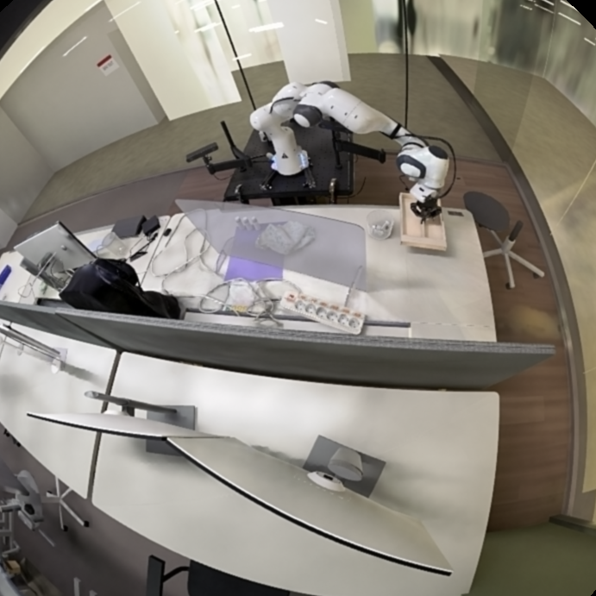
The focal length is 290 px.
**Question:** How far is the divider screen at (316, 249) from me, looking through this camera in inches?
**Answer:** About 36.8 inches.

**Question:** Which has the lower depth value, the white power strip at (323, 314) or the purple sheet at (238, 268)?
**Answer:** The white power strip.

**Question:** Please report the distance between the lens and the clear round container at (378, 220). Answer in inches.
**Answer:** About 47.2 inches.

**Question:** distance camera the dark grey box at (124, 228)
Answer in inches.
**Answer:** About 59.6 inches.

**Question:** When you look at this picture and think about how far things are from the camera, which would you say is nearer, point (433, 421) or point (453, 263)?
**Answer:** Point (433, 421).

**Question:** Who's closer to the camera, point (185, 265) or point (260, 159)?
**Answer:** Point (185, 265).

